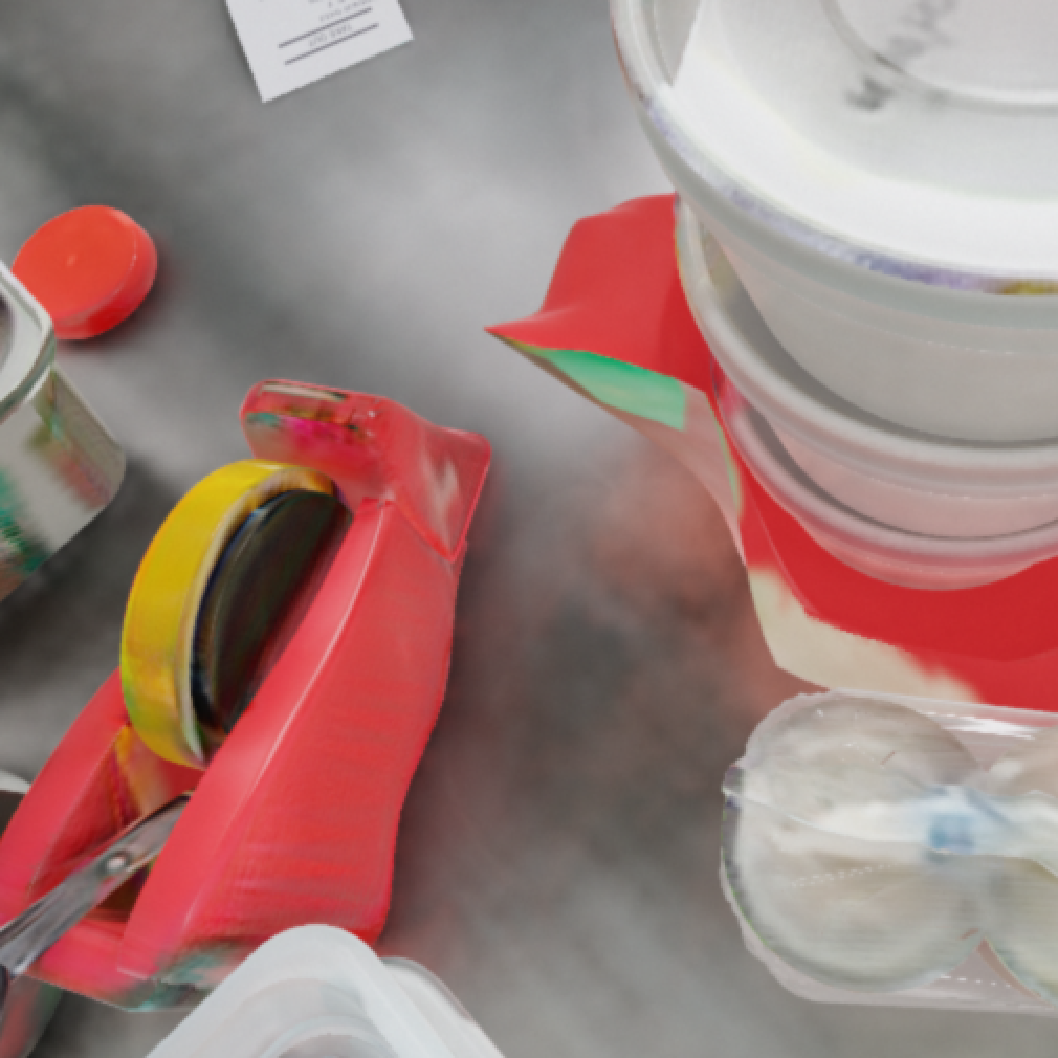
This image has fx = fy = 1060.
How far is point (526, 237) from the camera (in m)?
0.457
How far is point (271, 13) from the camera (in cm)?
52.7
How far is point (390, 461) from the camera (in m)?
0.338
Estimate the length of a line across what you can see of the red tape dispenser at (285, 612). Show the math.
Physical span ≈ 17.7 cm
Edge pixels: (145, 1011), (363, 393)
Span in the image = √((363 - 145)² + (1011 - 393)²) = 655 px
